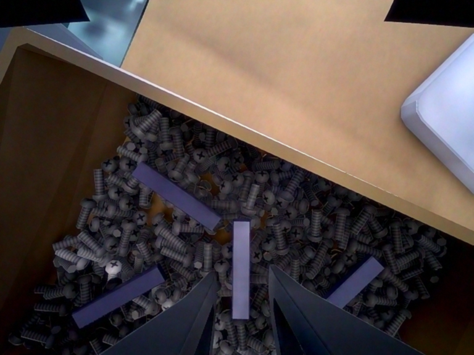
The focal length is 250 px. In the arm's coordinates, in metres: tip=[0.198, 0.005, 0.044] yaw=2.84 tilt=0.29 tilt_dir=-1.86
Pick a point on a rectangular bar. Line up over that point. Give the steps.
Rectangular bar: pixel (242, 240)
Spot straight below the gripper: (242, 271)
Gap right in the picture ≈ 0.000 m
Gap up in the picture ≈ 0.016 m
Picture right, in the arm's axes = (cos(yaw), sin(yaw)) = (cos(2.84), sin(2.84)) = (-0.955, 0.297)
Picture up, in the arm's axes = (-sin(yaw), cos(yaw)) = (-0.297, -0.955)
Move = gap right · picture right + gap up · picture up = 0.000 · (-0.955, 0.297) + 0.016 · (-0.297, -0.955) = (-0.005, -0.015) m
Target = tip + move = (0.198, 0.005) + (-0.005, -0.015) = (0.193, -0.010) m
Distance to move = √((-0.005)² + (-0.015)²) = 0.016 m
Lined up before moving (within 0.02 m)? 0.016 < 0.02, so yes
